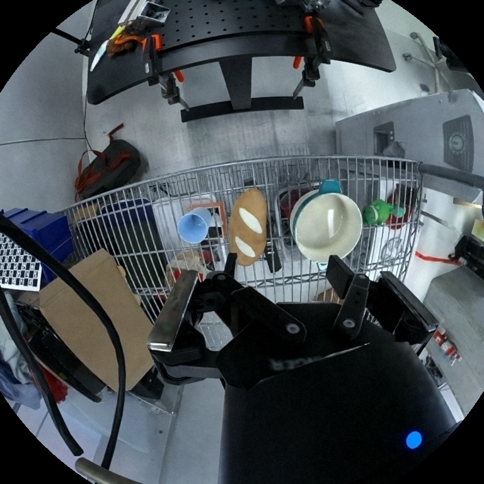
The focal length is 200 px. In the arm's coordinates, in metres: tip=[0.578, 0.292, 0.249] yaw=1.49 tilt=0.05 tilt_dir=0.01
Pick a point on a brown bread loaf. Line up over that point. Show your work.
Brown bread loaf: at (249, 222)
Where the gripper would land: (266, 212)
Offset right in the image ≈ -0.027 m
Offset up in the image ≈ -0.013 m
Image right, in the arm's axes = (cos(yaw), sin(yaw)) = (cos(1.49), sin(1.49)) = (0.081, 0.997)
Image up, in the arm's axes = (-sin(yaw), cos(yaw)) = (-0.997, 0.081)
Move = offset right · image right + offset up · image up = -0.027 · (0.081, 0.997) + (-0.013) · (-0.997, 0.081) = (0.011, -0.028) m
New position = tip + move = (0.578, 0.292) + (0.011, -0.028) = (0.589, 0.264) m
Length of the move = √(0.011² + (-0.028)²) = 0.030 m
Lined up to begin with (within 0.02 m)? 0.030 ≥ 0.02, so no
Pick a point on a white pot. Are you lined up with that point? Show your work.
White pot: at (316, 229)
Where the gripper would land: (266, 212)
Offset right in the image ≈ 0.103 m
Offset up in the image ≈ -0.040 m
Image right, in the arm's axes = (cos(yaw), sin(yaw)) = (cos(1.49), sin(1.49)) = (0.081, 0.997)
Image up, in the arm's axes = (-sin(yaw), cos(yaw)) = (-0.997, 0.081)
Move = offset right · image right + offset up · image up = 0.103 · (0.081, 0.997) + (-0.040) · (-0.997, 0.081) = (0.048, 0.099) m
New position = tip + move = (0.578, 0.292) + (0.048, 0.099) = (0.626, 0.391) m
Length of the move = √(0.048² + 0.099²) = 0.110 m
Lined up (within 0.02 m)? 0.110 ≥ 0.02, so no
